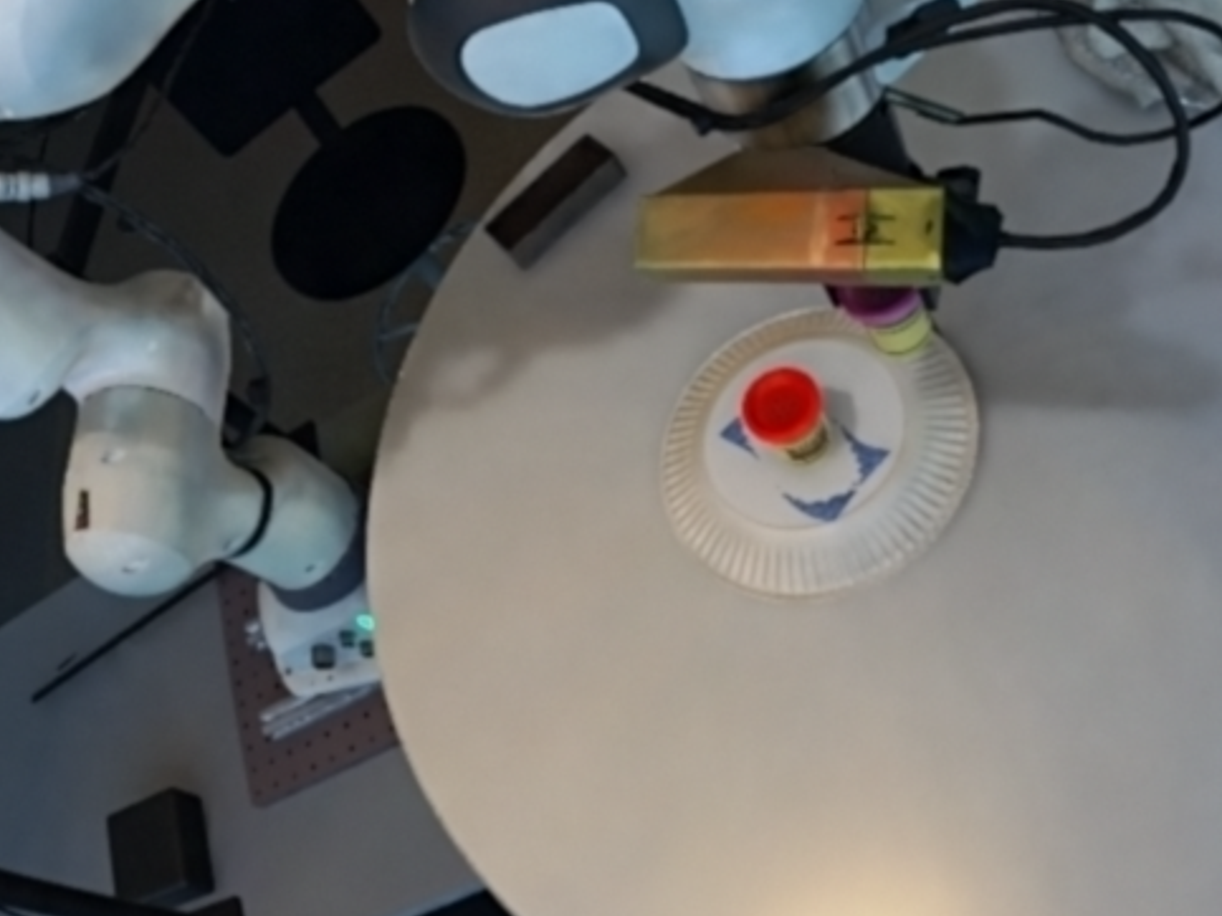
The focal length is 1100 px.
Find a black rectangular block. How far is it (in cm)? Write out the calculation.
Location: (545, 211)
Edge pixels: (501, 252), (611, 149)
Apparent size = sqrt((611 - 501)^2 + (252 - 149)^2) = 151 px
Actual size: about 12.8 cm
Depth = focal length * actual size / apparent size = 1100 * 12.8 / 151 = 93.2 cm
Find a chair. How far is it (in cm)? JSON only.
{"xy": [299, 34], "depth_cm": 176.1}
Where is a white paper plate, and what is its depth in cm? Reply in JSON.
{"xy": [729, 532], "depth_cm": 71.7}
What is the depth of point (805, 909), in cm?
58.2
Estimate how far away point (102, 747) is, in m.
1.057
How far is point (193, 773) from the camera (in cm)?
100.4
